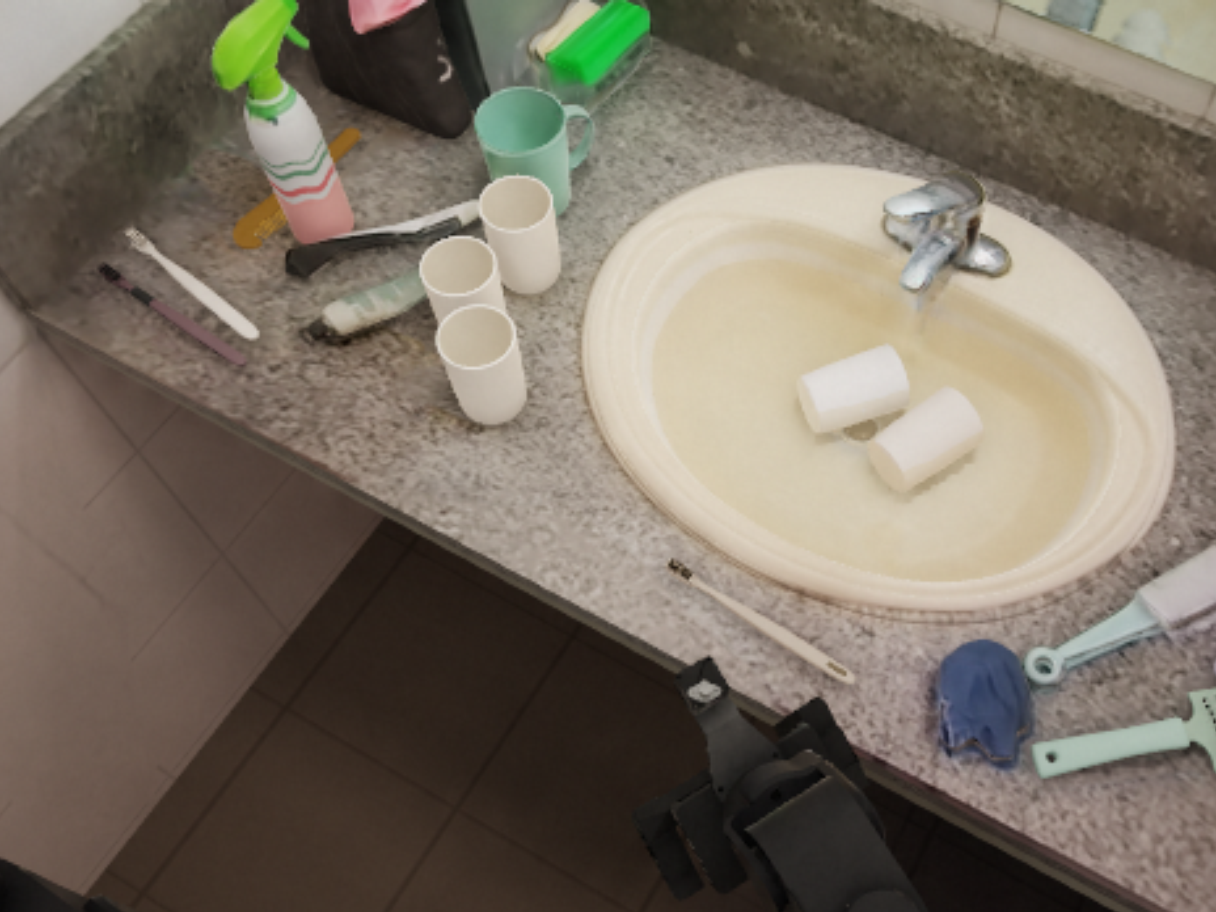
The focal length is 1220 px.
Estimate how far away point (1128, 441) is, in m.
1.081
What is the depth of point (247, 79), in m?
0.972
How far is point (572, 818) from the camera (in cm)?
171.0
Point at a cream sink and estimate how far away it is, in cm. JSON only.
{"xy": [1026, 321], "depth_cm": 114.2}
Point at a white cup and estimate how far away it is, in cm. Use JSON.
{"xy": [918, 446], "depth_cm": 111.2}
